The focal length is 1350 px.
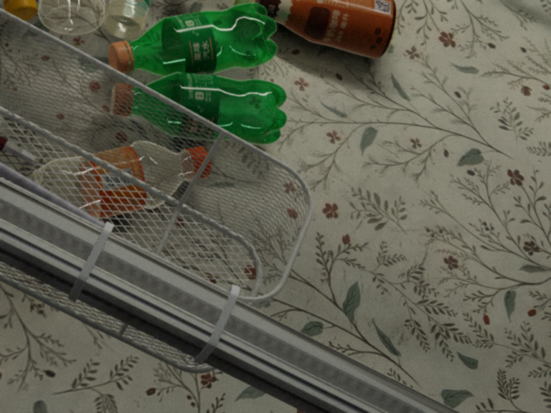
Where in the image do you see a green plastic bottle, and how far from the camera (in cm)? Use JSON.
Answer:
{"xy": [217, 34], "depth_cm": 126.6}

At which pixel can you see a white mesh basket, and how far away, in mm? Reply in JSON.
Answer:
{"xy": [105, 329], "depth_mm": 811}

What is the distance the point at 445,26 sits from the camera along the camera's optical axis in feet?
4.685

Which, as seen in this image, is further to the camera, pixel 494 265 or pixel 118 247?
pixel 494 265

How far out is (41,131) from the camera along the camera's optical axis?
850 mm

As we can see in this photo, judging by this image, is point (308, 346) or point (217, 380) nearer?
point (308, 346)

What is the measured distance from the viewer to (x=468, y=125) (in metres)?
1.386

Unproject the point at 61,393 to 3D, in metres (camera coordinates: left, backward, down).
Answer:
(0.182, -1.149, 0.159)

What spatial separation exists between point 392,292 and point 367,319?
3.9 centimetres

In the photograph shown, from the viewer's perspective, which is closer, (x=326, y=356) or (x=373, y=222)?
(x=326, y=356)

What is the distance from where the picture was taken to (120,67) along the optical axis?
1.250m

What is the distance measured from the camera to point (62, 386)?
1.152 meters

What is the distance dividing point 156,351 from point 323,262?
0.476m

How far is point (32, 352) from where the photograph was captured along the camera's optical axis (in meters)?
1.156

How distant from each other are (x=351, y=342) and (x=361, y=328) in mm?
18

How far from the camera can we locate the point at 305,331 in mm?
1240

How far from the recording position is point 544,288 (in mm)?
1335

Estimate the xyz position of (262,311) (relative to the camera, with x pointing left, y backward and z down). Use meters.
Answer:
(0.011, -1.235, 0.096)

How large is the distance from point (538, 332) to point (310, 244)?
0.241m
